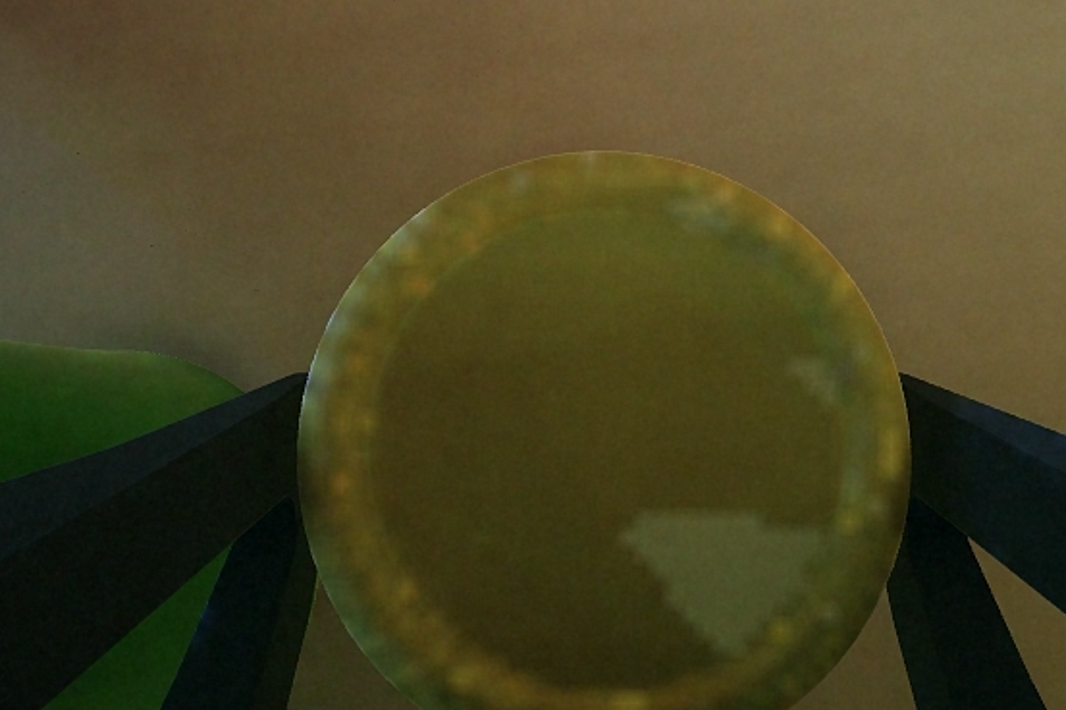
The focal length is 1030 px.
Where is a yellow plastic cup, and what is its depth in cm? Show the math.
Location: (617, 400)
Endpoints: (297, 446), (909, 446)
Apparent size = 909 − 297 = 612 px
Physical size ≈ 5.1 cm
Distance = focal length × physical size ÷ apparent size = 1030 × 5.1 ÷ 612 = 8.6 cm
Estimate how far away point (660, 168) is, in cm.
9.2
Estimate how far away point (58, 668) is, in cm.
6.0
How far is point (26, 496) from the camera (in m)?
0.066
